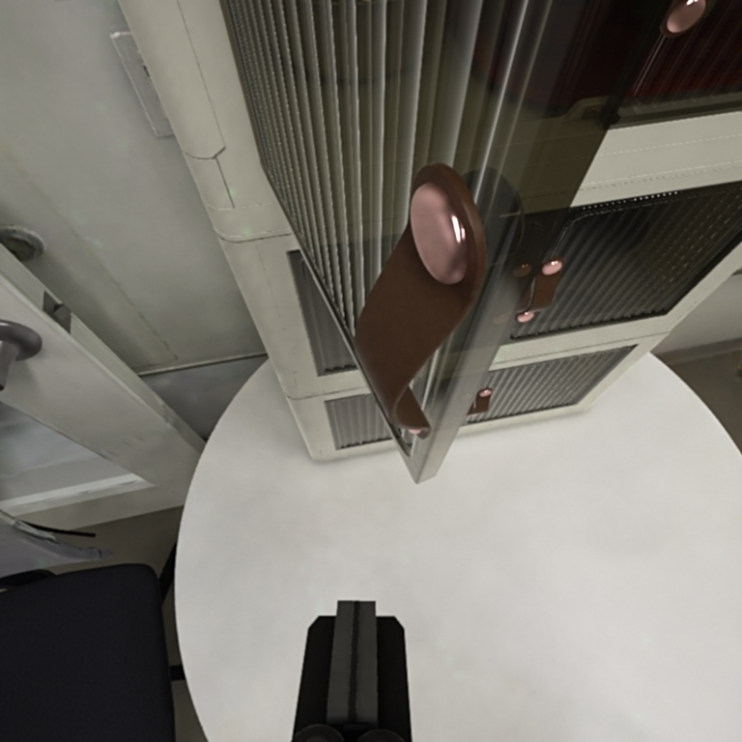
Seen from the wrist camera, the surface at (268, 232) is offset from the fingertips by 61 mm left.
In the tool frame, the surface at (653, 150) is offset from the fingertips by 182 mm right, 164 mm up and 218 mm forward.
The arm's lateral step to align the jaws with the surface at (177, 36) is 75 mm left.
To bring the jaws onto the surface at (177, 36) vertically in the wrist view, the gripper should travel 189 mm up.
